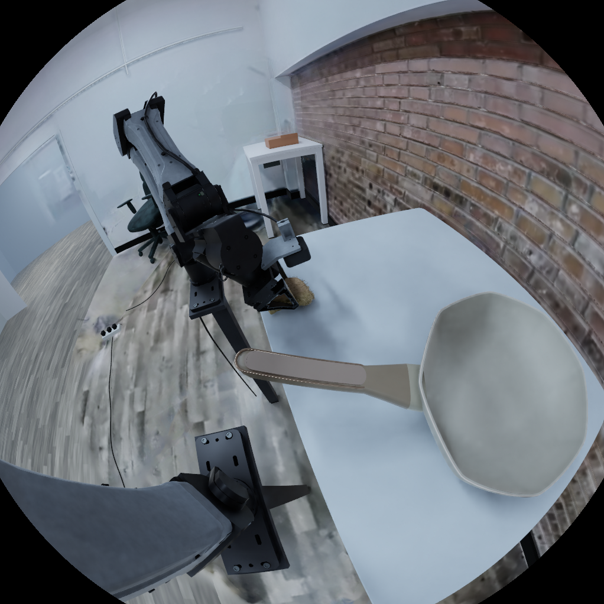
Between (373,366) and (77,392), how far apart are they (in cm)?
206.7

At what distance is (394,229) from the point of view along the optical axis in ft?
2.02

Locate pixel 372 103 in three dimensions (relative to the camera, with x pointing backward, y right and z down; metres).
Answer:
(-0.850, 0.342, -0.962)

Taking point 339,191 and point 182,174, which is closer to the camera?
point 182,174

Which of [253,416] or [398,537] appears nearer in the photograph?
[398,537]

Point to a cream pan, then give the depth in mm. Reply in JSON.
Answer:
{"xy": [515, 406], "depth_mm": 250}

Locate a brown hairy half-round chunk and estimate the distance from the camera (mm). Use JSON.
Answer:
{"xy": [307, 297], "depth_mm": 445}

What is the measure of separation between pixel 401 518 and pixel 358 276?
1.459ft

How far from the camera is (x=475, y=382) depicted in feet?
0.97

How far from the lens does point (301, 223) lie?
2211 millimetres

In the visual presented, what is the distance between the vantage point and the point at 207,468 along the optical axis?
248 mm

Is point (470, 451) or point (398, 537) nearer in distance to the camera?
point (398, 537)

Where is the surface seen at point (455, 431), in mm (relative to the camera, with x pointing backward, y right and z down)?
(-252, 212, 179)

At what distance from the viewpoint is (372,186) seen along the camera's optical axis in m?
1.20

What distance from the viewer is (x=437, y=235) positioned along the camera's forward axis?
22.76 inches

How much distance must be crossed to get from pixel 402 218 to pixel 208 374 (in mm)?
1186

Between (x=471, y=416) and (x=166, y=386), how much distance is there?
1411mm

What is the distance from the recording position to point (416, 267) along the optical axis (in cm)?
49.8

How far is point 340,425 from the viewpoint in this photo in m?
0.30
